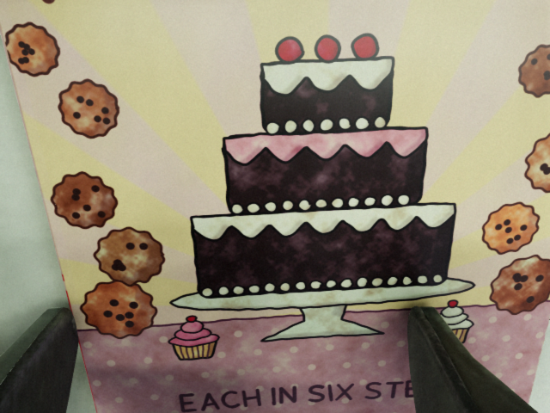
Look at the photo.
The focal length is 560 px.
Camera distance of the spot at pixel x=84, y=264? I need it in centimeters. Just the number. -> 13.9
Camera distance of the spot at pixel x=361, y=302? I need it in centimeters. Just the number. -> 15.0
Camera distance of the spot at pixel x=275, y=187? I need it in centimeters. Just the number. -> 13.3
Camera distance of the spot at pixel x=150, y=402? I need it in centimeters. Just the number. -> 16.2
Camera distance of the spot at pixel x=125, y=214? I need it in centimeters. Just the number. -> 13.3
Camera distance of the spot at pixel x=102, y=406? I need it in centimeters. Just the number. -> 16.2
